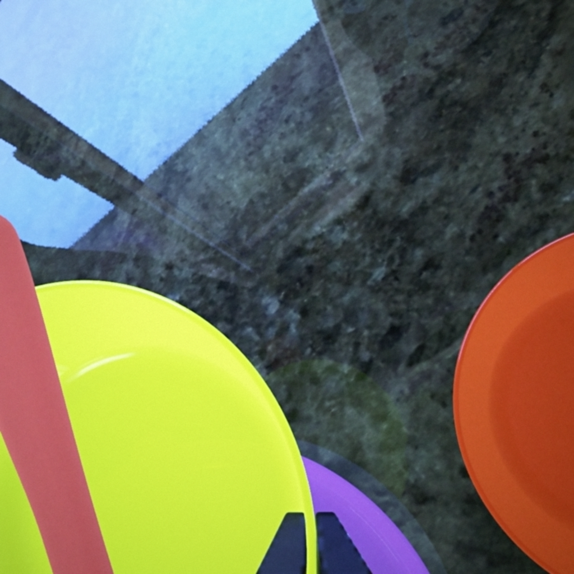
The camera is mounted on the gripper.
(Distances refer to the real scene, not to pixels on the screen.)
Distance of the spot at pixel column 319, row 570 relative to the spot at pixel column 352, row 569? -> Around 8mm.
I need the actual distance from the spot at pixel column 288, row 541 to the spot at pixel column 287, row 568, not the on-screen one. -> The distance is about 8mm.
Tell me how far into the scene the spot at pixel column 339, row 525 sits, measured from the camera. -> Somewhere near 125mm.
